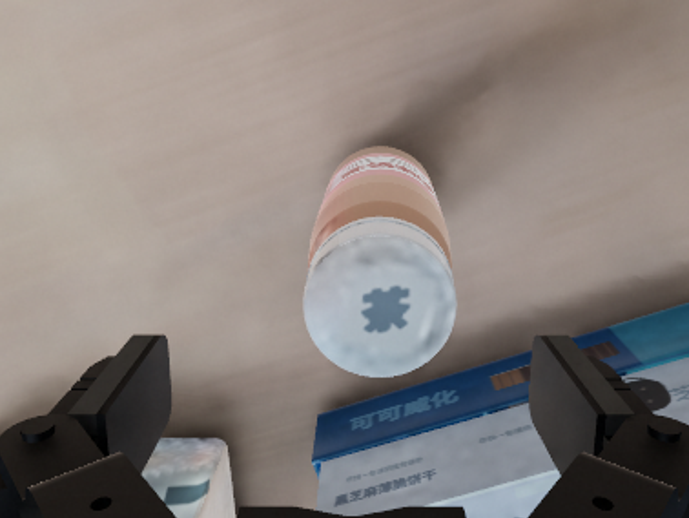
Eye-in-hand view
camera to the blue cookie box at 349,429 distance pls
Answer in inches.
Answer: 12.6 inches
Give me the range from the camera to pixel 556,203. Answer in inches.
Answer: 12.1 inches
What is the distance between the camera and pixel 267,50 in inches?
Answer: 11.4 inches
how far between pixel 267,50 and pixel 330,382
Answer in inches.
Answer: 7.0 inches
